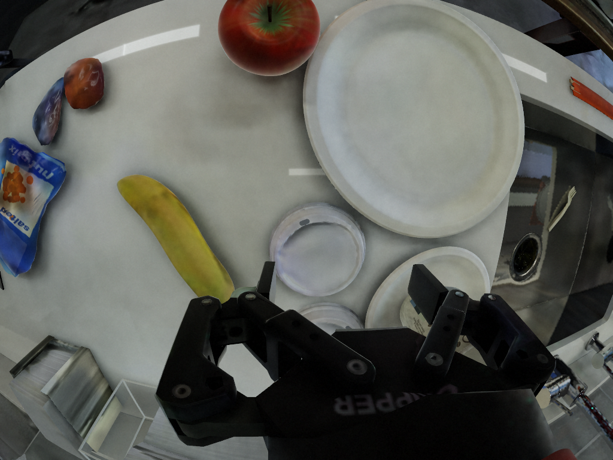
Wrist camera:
Side offset from my fingertips to the large white plate at (424, 110)? In centimetres, please. No need to be exact. Count left as positive.
-8

How far does the arm still need to advance before the fingertips are even with the large white plate at (424, 110)? In centimetres, please. No need to be exact.
7

on the wrist cam picture how far up or down is the large white plate at (424, 110) from where the fingers aim
In centimetres, please. No need to be exact. Count down as positive.
-12

Q: lateral offset of the spot at (289, 91) from the end effector's fingertips. In centimetres, please. No need to be exact. Use signs: + is left.
4

How much approach distance remains between the fingertips and the spot at (75, 189)? In centimetres, please. No need to be exact.
7

To center the spot at (471, 135) on the gripper's axis, what sideways and vertical motion is required? In centimetres, please. No need to be exact. Positive means left and down.
-14, -10

Is the white cup lid at (317, 256) still farther away than 2.5 cm along the line the tool tip is pointing?
yes

